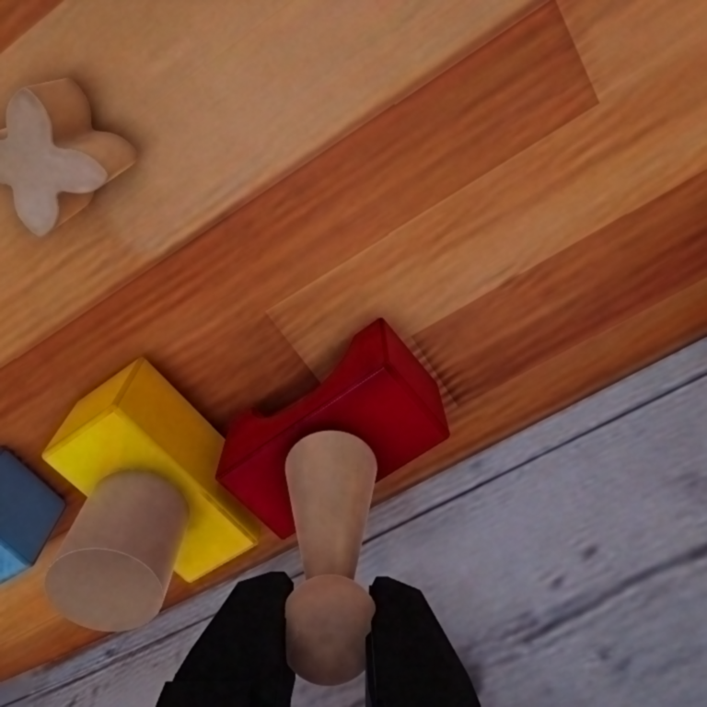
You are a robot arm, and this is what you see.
Prompt: need distance the wooden cylinder at 112,575 to the surface at 457,420
[cm] Number only.
Response: 11.0

Prompt: Is the wooden cylinder at 112,575 farther from the camera than the surface at 81,271? (yes/no)
Response: no

Prompt: How far away from the viewer does the surface at 97,495 sit (cm)? Number only.
Response: 16.8

Prompt: Let me know how far beyond the surface at 248,676 the surface at 550,372 sits along the viewing direction. [cm] Number only.
Response: 9.4

Prompt: So how far away from us is the surface at 569,279 in this picture (cm)? Number only.
Response: 18.4

